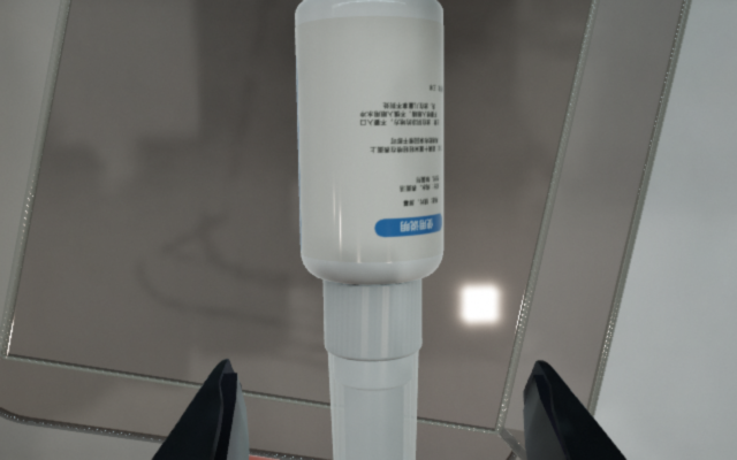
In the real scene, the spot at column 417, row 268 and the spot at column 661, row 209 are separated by 132 millimeters, point to point.
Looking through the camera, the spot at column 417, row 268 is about 141 millimeters away.
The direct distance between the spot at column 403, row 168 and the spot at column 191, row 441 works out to 68 millimeters.
